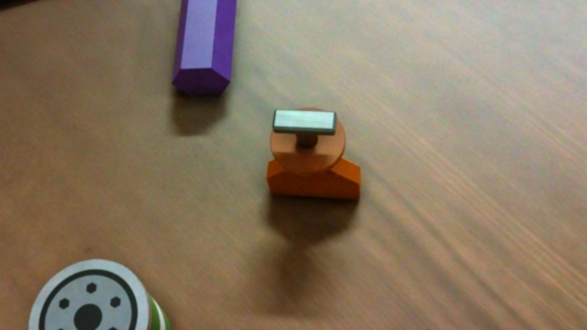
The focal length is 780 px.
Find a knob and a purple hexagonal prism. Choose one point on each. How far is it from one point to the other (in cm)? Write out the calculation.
Knob: at (316, 138), depth ≈ 30.4 cm
Purple hexagonal prism: at (203, 3), depth ≈ 37.6 cm
Gap in the image plane ≈ 8.1 cm
Depth gap = 37.6 - 30.4 = 7.2 cm
Distance = sqrt(gap in the image plane^2 + depth gap^2) = sqrt(8.1^2 + 7.2^2) = 10.8 cm
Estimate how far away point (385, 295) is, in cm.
32.0
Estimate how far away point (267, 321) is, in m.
0.322
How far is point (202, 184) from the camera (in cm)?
35.7
